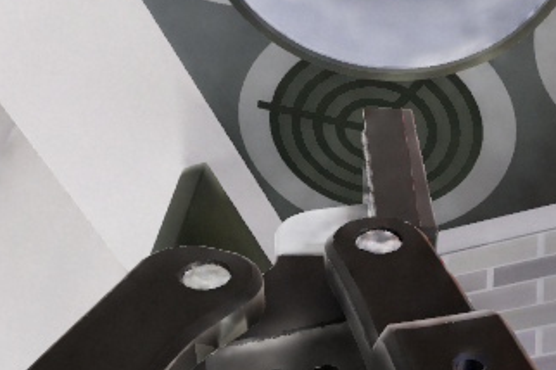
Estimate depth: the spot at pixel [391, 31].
0.419 meters
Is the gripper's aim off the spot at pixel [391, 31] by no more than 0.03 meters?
no
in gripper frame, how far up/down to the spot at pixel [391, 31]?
down by 0.064 meters
